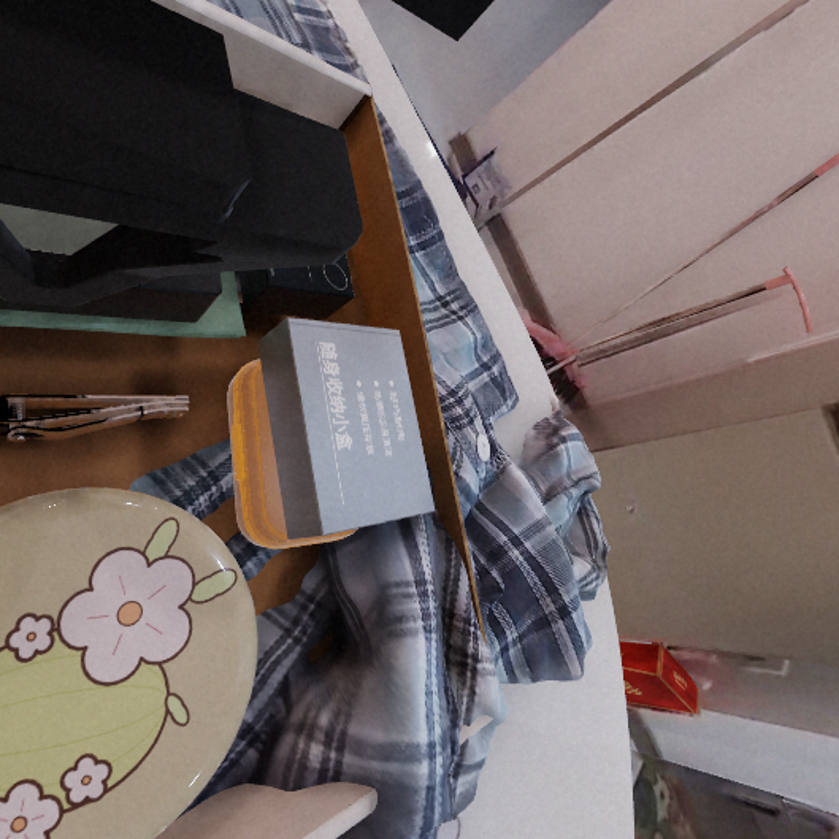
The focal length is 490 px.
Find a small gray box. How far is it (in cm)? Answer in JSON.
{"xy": [314, 368], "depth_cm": 14.7}
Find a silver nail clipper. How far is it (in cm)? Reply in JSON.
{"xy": [151, 408], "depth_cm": 15.0}
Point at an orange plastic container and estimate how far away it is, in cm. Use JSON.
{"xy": [254, 505], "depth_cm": 15.0}
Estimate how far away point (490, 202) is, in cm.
157.9
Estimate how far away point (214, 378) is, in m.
0.175
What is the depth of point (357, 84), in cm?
19.4
